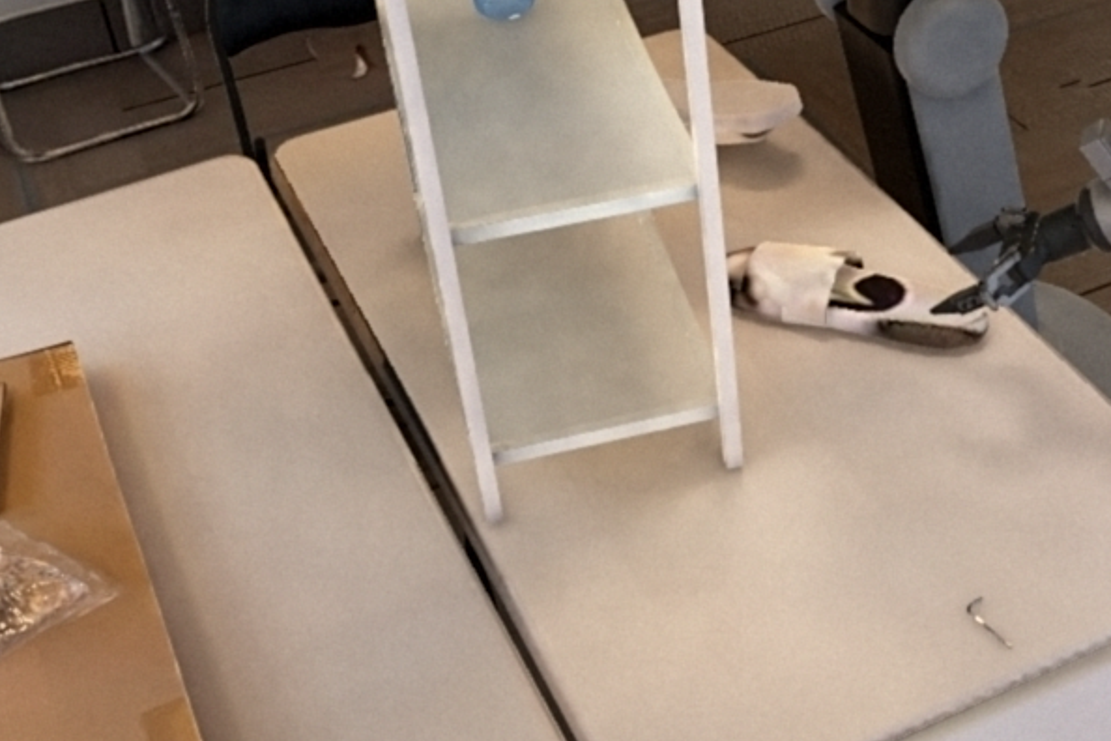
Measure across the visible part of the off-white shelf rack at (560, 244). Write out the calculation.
Physical size: about 25.9 cm
Edge pixels: (400, 113), (706, 52)
Size in the image = sqrt((706 - 400)^2 + (113 - 52)^2) = 312 px
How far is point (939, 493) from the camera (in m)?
1.75
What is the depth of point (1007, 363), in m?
1.90
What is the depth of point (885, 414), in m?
1.85
